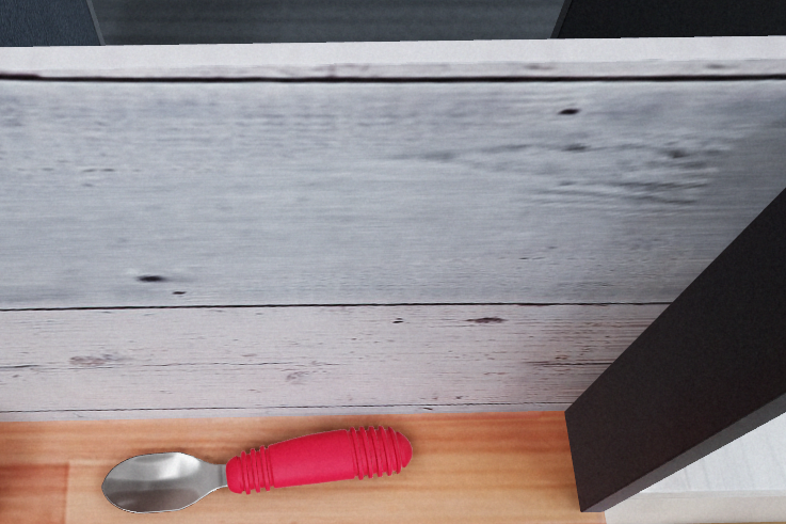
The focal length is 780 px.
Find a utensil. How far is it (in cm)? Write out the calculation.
Pixel: (183, 479)
Edges: (102, 490), (412, 449)
Size in the image = √((412 - 102)² + (490 - 449)²) = 313 px
Physical size ≈ 14.0 cm
Depth = focal length · physical size / size in the image = 780 · 14.0 / 313 = 34.9 cm
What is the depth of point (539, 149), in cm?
18.5
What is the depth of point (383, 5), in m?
1.483
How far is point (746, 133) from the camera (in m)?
0.181
